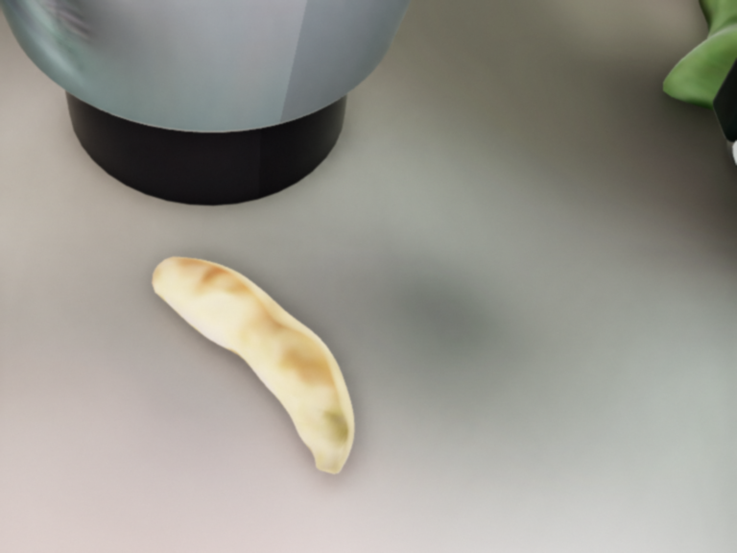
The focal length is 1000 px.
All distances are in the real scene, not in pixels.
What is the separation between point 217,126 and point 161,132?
42 millimetres

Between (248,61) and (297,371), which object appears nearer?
(248,61)

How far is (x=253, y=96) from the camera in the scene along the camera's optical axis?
0.364 m

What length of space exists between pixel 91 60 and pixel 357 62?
0.321ft

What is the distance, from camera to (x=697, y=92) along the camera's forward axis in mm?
518

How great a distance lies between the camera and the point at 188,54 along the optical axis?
335 mm

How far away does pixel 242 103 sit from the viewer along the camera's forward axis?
366mm

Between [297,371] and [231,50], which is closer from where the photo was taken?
[231,50]

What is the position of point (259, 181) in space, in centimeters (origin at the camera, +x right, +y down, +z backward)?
(-4.8, -4.2, -44.4)

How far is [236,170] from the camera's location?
432 mm

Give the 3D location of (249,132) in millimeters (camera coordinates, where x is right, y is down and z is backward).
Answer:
(-50, -60, -415)

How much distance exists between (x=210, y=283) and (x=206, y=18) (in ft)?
0.386

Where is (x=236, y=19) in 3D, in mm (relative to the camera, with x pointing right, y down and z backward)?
(-42, -82, -320)

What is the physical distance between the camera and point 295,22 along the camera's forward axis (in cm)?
33.0

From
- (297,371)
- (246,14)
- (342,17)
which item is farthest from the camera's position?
(297,371)

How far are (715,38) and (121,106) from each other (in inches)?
12.26

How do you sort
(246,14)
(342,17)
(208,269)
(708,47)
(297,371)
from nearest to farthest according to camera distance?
(246,14)
(342,17)
(297,371)
(208,269)
(708,47)

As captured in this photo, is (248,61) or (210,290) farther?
(210,290)

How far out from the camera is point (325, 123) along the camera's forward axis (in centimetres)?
44.8

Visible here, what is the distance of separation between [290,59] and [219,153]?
84 millimetres

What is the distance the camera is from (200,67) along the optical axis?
0.343 meters

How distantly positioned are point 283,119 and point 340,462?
0.132 m

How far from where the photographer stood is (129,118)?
0.380 meters
